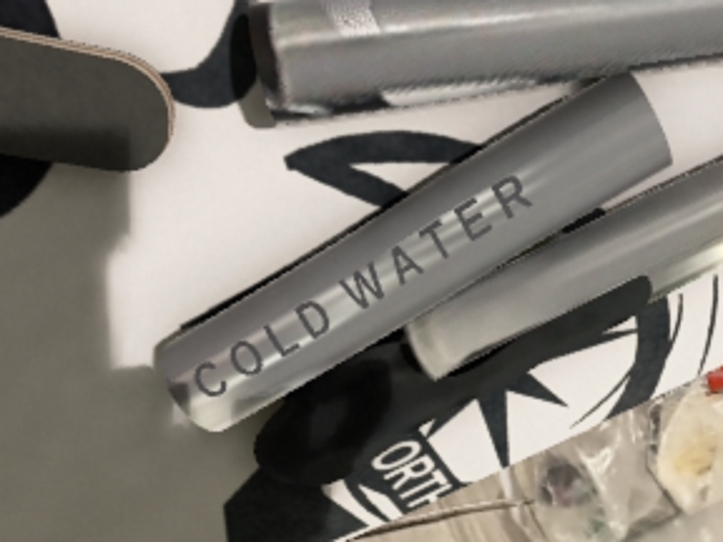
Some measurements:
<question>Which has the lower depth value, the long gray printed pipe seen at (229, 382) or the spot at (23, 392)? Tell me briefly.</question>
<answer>The long gray printed pipe seen at (229, 382), I think.</answer>
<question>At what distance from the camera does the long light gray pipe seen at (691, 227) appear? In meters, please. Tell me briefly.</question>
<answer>0.208 meters or so.</answer>
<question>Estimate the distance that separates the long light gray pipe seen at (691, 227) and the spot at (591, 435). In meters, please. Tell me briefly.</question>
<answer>They're about 0.449 meters apart.</answer>
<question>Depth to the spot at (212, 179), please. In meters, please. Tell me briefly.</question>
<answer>Estimated at 0.222 meters.</answer>
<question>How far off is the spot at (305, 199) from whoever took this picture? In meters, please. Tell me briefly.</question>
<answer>The depth is 0.225 meters.</answer>
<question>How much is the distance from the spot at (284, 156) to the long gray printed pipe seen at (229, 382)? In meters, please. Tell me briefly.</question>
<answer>Just about 0.063 meters.</answer>
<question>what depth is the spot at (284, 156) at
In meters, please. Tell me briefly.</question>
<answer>Depth: 0.219 meters.</answer>
